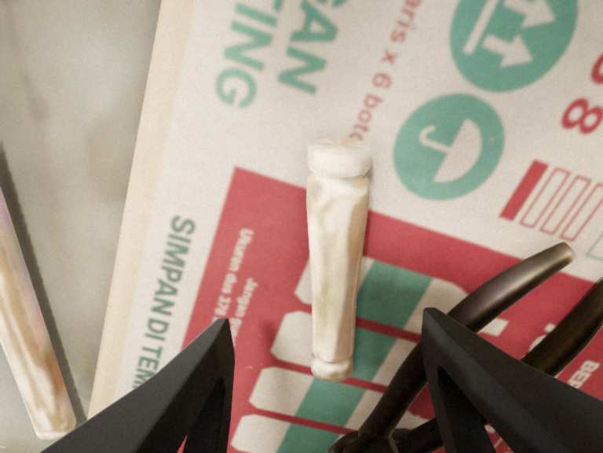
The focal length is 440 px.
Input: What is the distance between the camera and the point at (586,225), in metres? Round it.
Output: 0.14
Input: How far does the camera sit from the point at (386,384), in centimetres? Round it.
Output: 17
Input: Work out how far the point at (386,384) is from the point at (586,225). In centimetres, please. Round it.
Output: 9
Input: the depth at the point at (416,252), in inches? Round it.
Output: 6
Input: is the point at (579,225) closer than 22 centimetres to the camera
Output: yes
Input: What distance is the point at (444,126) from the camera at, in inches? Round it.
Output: 5
